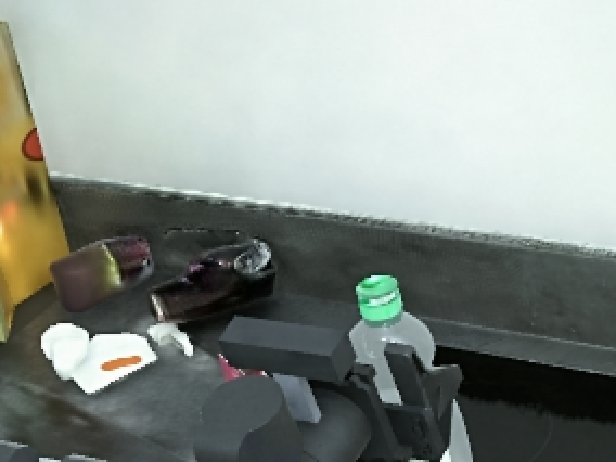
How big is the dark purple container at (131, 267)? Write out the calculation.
Physical size ≈ 10.7 cm
Opposite edges: (56, 292), (149, 250)
Size in pixels = √((149 - 56)² + (292 - 250)²) = 102 px
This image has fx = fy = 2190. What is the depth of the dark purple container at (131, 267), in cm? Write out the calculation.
Distance from the camera = focal length · physical size / size in pixels = 2190 · 10.7 / 102 = 229.7 cm
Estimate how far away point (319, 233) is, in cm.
217.0
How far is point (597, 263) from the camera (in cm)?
198.4
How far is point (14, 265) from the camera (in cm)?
234.5
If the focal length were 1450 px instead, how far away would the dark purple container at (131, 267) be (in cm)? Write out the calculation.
Distance from the camera = focal length · physical size / size in pixels = 1450 · 10.7 / 102 = 152.1 cm
